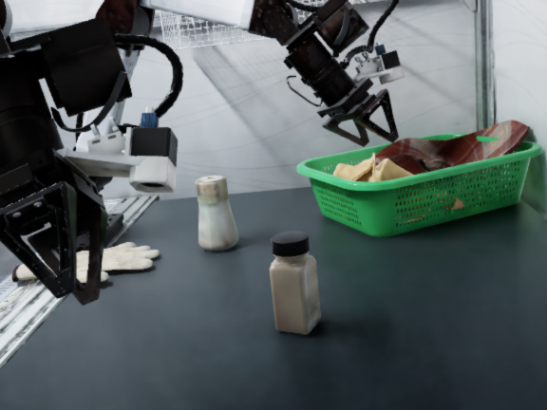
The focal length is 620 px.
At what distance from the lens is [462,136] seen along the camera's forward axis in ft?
3.980

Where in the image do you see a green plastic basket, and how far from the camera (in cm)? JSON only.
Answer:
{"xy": [370, 202], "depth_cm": 95.9}

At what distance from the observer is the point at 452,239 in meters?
0.943

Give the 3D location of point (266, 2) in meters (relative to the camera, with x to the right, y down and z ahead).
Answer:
(-0.011, -0.304, 0.936)

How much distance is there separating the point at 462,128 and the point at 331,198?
1.493 ft

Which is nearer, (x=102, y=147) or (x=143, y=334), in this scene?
(x=102, y=147)

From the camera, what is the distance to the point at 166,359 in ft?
2.204

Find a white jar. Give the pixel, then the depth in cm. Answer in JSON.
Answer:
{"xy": [212, 235], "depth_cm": 99.2}

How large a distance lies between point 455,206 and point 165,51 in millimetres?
598

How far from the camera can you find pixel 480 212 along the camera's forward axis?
104.9cm

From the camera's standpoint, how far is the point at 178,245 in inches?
41.71

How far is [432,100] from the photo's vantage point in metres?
1.347

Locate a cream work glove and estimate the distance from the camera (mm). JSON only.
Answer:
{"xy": [111, 256], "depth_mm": 993}

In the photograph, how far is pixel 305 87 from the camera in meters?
1.360

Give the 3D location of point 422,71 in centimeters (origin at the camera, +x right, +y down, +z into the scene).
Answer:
(31.5, -28.3, 133.3)

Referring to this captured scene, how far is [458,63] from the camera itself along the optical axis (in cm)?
132.2

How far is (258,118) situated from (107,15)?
0.484 meters

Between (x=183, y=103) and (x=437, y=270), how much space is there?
75.3cm

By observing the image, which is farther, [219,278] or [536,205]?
[536,205]

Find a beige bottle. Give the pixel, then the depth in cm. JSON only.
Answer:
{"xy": [289, 312], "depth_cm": 69.1}

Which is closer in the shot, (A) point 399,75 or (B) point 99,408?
(B) point 99,408
